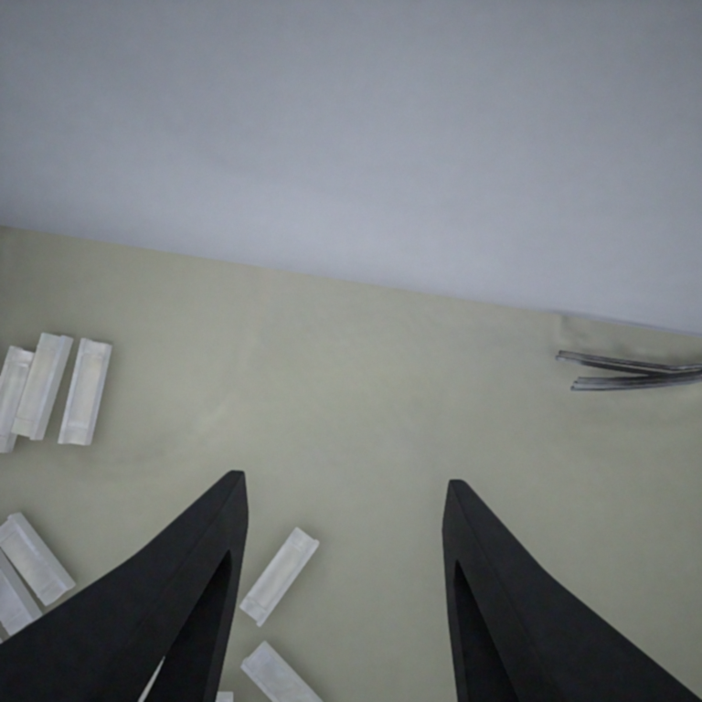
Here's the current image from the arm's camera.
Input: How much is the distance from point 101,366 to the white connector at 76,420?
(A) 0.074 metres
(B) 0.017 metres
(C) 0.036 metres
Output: (B) 0.017 metres
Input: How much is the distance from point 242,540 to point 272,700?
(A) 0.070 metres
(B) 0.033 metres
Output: (A) 0.070 metres
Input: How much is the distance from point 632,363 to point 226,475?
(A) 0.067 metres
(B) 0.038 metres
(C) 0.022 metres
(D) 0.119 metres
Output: (D) 0.119 metres
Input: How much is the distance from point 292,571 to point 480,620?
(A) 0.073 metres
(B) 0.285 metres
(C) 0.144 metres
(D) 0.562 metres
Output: (A) 0.073 metres
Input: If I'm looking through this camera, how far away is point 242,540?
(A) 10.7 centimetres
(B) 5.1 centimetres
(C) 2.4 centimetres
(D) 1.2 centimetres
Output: (A) 10.7 centimetres
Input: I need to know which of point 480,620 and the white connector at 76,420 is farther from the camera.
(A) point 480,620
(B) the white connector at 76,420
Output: (B) the white connector at 76,420
